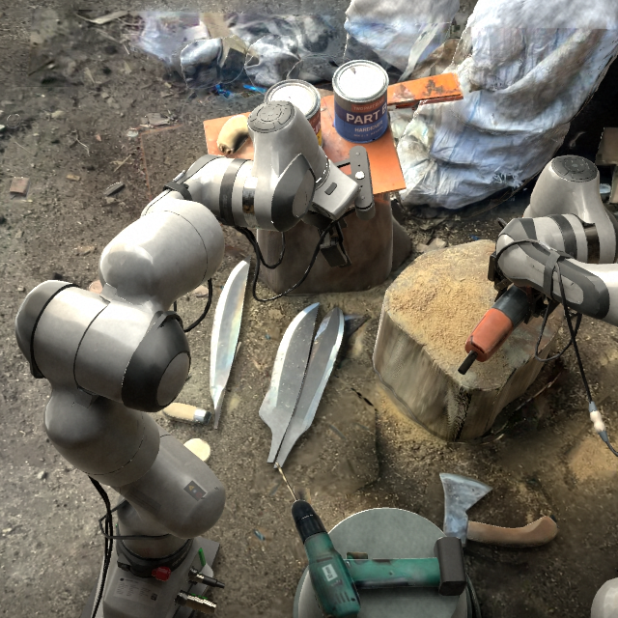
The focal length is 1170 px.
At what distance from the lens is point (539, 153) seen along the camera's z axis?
2358mm

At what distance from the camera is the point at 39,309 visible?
1371 millimetres

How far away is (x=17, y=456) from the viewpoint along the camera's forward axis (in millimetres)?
2064

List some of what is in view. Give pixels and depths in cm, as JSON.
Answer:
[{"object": "tool handle", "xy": [204, 419], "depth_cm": 211.6}, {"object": "small hatchet", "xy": [539, 533], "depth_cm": 199.1}, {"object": "green cordless drill", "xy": [322, 553], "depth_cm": 171.7}, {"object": "machete blade", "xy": [227, 304], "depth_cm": 227.1}]

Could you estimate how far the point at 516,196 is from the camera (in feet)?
8.10

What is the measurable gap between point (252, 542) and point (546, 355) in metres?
0.63

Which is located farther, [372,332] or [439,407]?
[372,332]

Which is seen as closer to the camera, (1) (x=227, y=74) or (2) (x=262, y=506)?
(2) (x=262, y=506)

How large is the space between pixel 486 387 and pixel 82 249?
2.840ft

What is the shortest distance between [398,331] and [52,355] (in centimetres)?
82.2

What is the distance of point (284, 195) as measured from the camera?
1.63m

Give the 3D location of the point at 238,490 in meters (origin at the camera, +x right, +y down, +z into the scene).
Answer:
(-0.124, 0.316, 2.046)

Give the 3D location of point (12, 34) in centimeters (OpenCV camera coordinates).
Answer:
(-68.5, -63.3, 270.6)

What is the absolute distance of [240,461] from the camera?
6.828ft

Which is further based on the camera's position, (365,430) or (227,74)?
(227,74)

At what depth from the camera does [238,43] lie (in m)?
2.65

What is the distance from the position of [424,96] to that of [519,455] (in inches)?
26.92

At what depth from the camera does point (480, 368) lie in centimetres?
200.3
